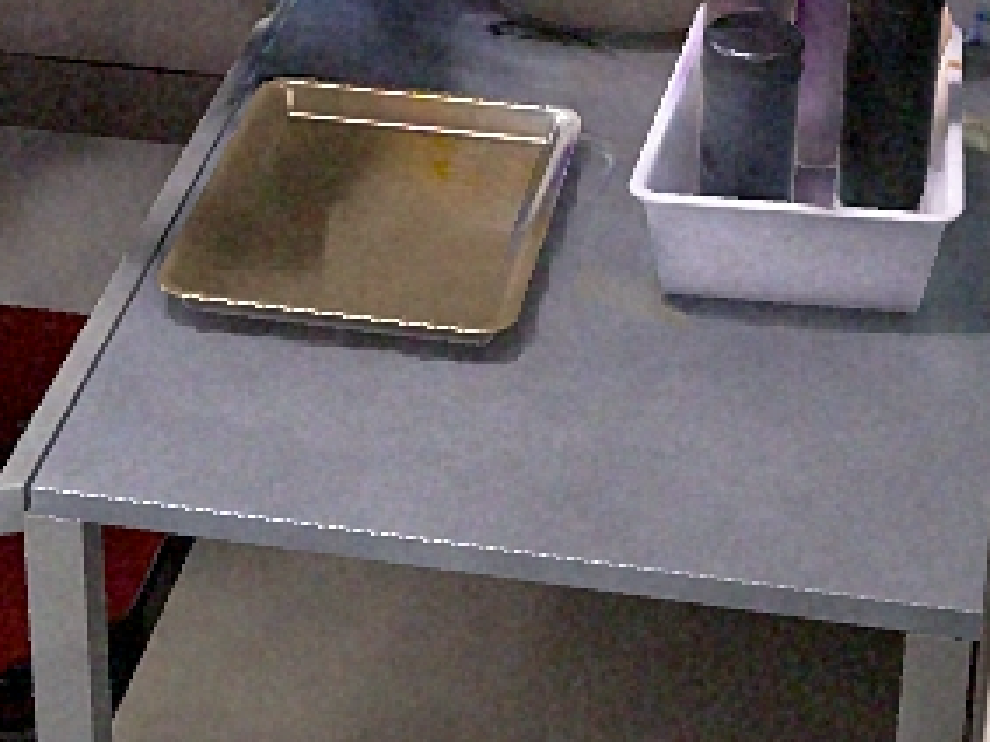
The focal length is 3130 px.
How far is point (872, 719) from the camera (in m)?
2.182
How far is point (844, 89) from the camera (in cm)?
226.9
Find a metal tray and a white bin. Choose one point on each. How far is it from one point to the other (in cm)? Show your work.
Metal tray: pixel (453, 173), depth: about 235.7 cm
White bin: pixel (788, 246), depth: about 217.2 cm
Gap across the image: about 23.7 cm
Depth gap = 235.7 - 217.2 = 18.5 cm
Straight-line distance = sqrt(gap across the image^2 + depth gap^2) = sqrt(23.7^2 + 18.5^2) = 30.1 cm
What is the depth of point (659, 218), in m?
2.172
